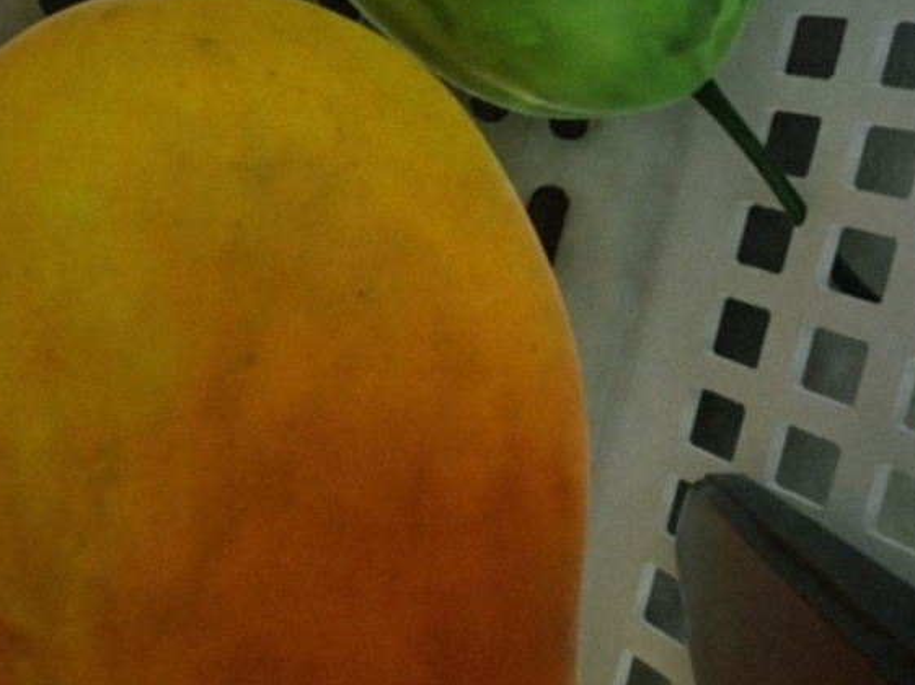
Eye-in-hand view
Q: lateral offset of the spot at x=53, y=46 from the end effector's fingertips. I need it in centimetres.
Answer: Left: 1.7 centimetres
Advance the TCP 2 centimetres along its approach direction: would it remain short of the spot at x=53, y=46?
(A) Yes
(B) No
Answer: B
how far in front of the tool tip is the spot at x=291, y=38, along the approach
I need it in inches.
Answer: 0.4 inches
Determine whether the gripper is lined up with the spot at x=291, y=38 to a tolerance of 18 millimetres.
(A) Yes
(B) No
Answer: B
